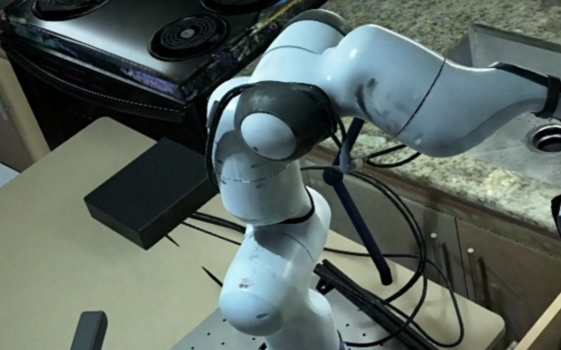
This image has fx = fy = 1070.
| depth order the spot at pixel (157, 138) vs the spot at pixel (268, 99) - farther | spot at pixel (157, 138) |
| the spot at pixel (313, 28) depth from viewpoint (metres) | 1.29 |
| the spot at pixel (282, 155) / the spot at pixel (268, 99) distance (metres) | 0.07 |
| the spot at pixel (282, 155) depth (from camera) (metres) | 1.23 |
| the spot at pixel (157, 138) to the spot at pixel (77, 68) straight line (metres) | 0.28 |
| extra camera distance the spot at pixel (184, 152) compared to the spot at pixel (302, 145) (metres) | 1.10 |
